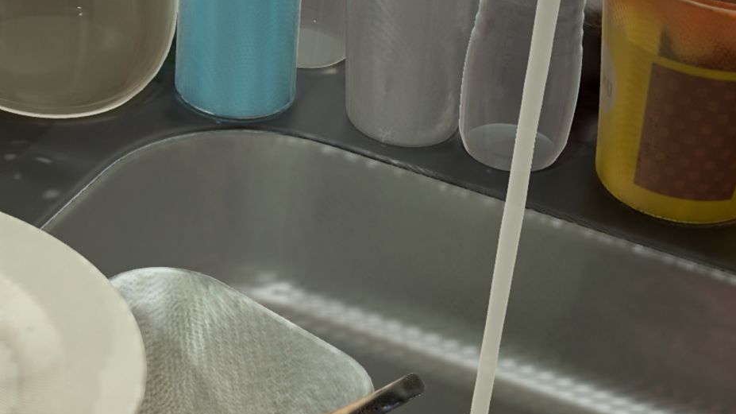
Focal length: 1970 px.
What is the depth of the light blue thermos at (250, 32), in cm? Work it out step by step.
Actual size ≈ 6.2 cm
Edges: (177, 29), (298, 34)
Size in pixels = sqrt((298 - 177)^2 + (34 - 29)^2) = 121 px
Distance from the camera = focal length * actual size / size in pixels = 1970 * 6.2 / 121 = 100.9 cm
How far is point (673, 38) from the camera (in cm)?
93.2
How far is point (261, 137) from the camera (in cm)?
102.5
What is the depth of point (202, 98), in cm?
102.3
